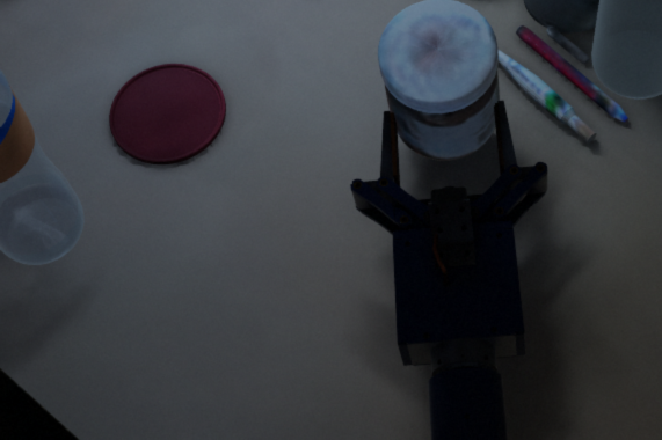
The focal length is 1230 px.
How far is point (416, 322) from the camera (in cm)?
79.1
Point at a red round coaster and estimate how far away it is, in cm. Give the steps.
Pixel: (166, 123)
Opposite edges: (110, 114), (226, 114)
Apparent size = 226 - 110 = 116 px
Real size ≈ 9.3 cm
Distance = focal length · real size / apparent size = 1230 · 9.3 / 116 = 98.6 cm
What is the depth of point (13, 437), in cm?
121.5
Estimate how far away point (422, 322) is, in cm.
79.1
